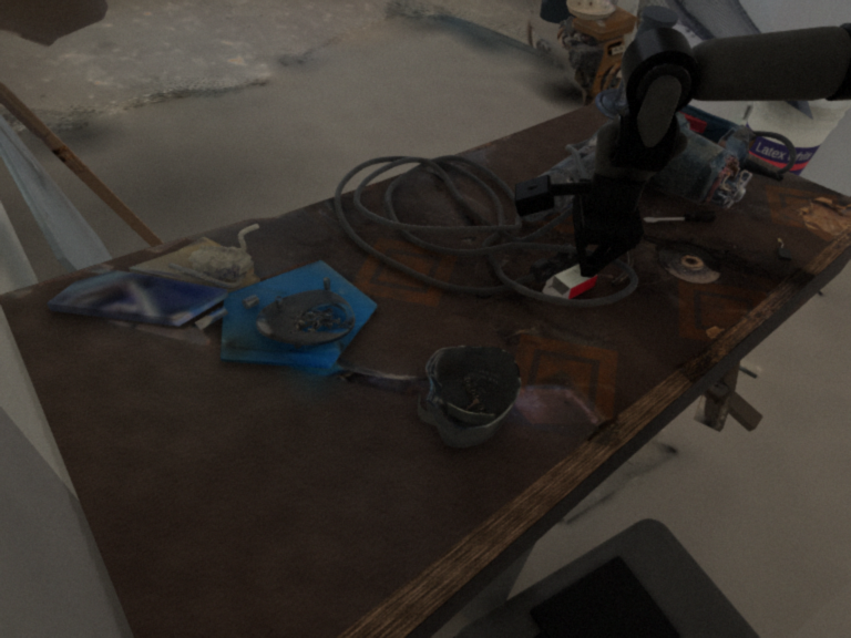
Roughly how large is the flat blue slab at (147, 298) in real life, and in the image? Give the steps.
Actual size ≈ 17.4 cm
Edges: (65, 288), (212, 306)
Size in pixels = sqrt((212 - 65)^2 + (306 - 288)^2) = 148 px
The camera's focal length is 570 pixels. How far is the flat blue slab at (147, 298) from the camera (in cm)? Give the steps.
Distance = focal length * actual size / size in pixels = 570 * 17.4 / 148 = 67.0 cm
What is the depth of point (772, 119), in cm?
212.8
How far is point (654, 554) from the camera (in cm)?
102.6
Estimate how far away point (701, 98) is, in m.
0.530
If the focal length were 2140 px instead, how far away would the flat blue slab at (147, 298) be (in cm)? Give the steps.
Distance = focal length * actual size / size in pixels = 2140 * 17.4 / 148 = 251.6 cm
